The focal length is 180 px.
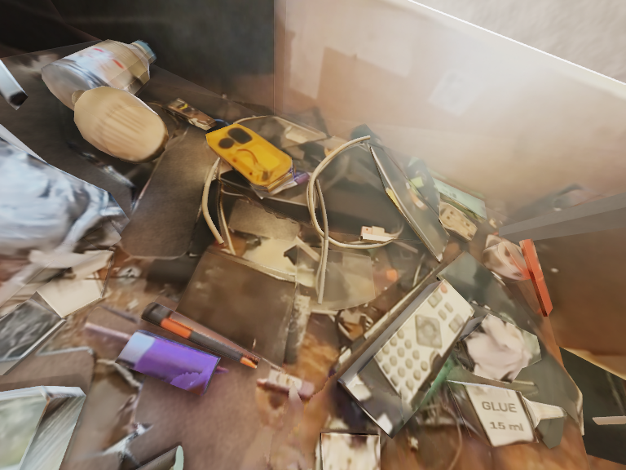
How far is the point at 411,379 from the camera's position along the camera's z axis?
0.476ft

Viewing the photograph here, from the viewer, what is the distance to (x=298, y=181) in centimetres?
22.6

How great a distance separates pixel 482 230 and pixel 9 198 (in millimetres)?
501

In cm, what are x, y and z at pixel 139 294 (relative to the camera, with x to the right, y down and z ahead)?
(-15.4, 5.2, 16.1)

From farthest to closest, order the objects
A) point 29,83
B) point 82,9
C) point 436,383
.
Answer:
point 82,9
point 29,83
point 436,383

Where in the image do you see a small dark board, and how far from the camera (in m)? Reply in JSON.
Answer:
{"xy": [175, 110], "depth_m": 0.282}

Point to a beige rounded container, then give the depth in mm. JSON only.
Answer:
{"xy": [107, 120], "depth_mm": 175}

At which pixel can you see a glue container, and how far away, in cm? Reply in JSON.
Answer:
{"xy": [496, 405], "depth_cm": 14.9}

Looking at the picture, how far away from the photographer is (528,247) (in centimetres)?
22.3

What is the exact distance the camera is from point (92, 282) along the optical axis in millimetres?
154

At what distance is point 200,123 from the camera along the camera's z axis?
27.8 cm

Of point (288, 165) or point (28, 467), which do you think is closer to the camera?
point (28, 467)

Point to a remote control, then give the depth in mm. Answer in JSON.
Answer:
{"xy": [394, 391], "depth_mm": 139}

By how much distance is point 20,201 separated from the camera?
0.125 m

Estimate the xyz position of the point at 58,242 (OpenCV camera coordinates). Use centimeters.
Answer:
(-19.7, 0.6, 14.0)

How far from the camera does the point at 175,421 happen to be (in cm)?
12.7

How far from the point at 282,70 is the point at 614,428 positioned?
1.247 m

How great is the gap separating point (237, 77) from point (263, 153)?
0.604 ft

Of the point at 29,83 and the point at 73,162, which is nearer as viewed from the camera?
the point at 73,162

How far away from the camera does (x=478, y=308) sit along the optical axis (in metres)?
0.212

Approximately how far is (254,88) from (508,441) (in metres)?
0.498
